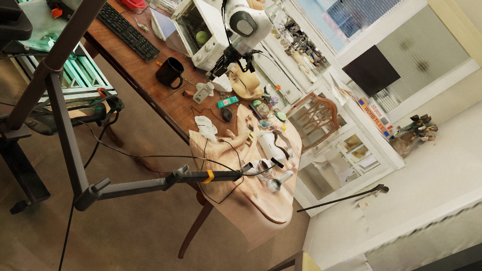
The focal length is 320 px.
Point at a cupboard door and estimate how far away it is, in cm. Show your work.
Location: (338, 145)
Endpoints: (302, 193), (373, 145)
Size in the image = √((373 − 302)² + (193 − 145)²) = 86 px
Real size ≈ 85.8 cm
Depth = focal length × real size / size in the image = 320 × 85.8 / 86 = 319.3 cm
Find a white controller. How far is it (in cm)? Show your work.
Location: (275, 184)
Endpoints: (268, 188), (292, 176)
Size in the image = √((292 − 268)² + (188 − 176)²) = 27 px
Real size ≈ 12.3 cm
Depth = focal length × real size / size in the image = 320 × 12.3 / 27 = 145.8 cm
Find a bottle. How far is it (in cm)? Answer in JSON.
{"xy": [206, 90], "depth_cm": 141.5}
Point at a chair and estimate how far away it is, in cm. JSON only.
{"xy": [333, 108], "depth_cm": 287.0}
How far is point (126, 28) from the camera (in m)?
1.36
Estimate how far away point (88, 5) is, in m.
0.58
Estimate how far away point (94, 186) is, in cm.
52.1
